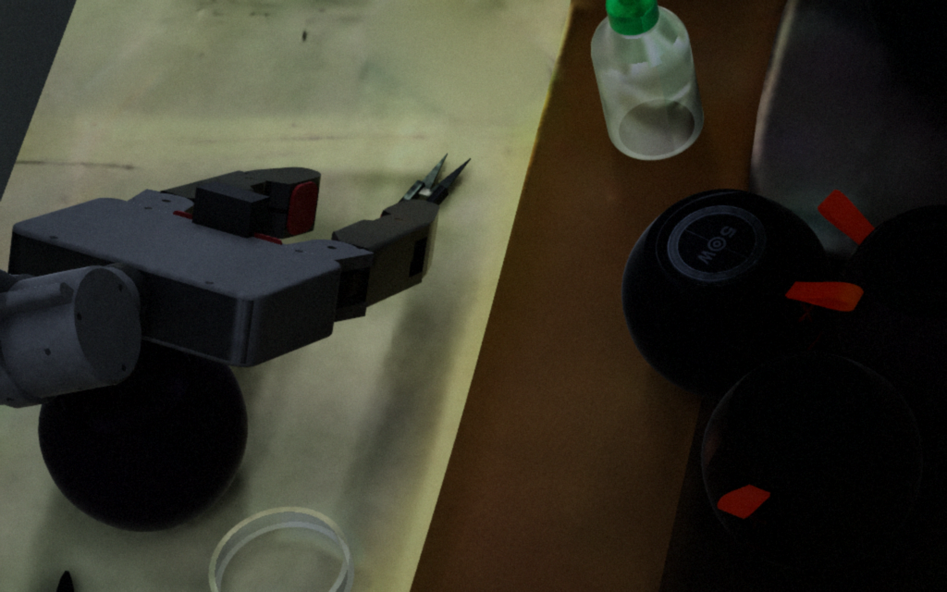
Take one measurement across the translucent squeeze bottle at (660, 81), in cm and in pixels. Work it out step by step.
True size: about 6.5 cm
Endpoints: (600, 95), (696, 74)
Size in pixels = sqrt((696 - 600)^2 + (95 - 74)^2) = 98 px
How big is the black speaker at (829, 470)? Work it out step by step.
True size: about 13.1 cm
Endpoints: (713, 412), (910, 511)
Size in pixels = sqrt((910 - 713)^2 + (511 - 412)^2) = 220 px
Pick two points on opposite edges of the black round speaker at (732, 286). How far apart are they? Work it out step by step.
True size: about 13.1 cm
Endpoints: (645, 359), (807, 224)
Size in pixels = sqrt((807 - 645)^2 + (359 - 224)^2) = 211 px
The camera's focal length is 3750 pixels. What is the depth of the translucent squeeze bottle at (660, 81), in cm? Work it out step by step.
Depth = focal length * true size / size in pixels = 3750 * 6.5 / 98 = 248.7 cm
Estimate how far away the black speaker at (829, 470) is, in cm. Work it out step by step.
Depth = focal length * true size / size in pixels = 3750 * 13.1 / 220 = 223.3 cm
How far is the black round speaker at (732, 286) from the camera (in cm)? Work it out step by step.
Depth = focal length * true size / size in pixels = 3750 * 13.1 / 211 = 232.8 cm
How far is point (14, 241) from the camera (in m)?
2.255
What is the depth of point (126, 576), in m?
2.372
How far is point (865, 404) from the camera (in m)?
2.217
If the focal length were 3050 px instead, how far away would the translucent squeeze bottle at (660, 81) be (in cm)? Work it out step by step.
Depth = focal length * true size / size in pixels = 3050 * 6.5 / 98 = 202.3 cm
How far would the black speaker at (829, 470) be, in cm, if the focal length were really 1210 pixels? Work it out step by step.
Depth = focal length * true size / size in pixels = 1210 * 13.1 / 220 = 72.0 cm
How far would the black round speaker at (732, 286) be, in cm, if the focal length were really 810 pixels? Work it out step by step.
Depth = focal length * true size / size in pixels = 810 * 13.1 / 211 = 50.3 cm
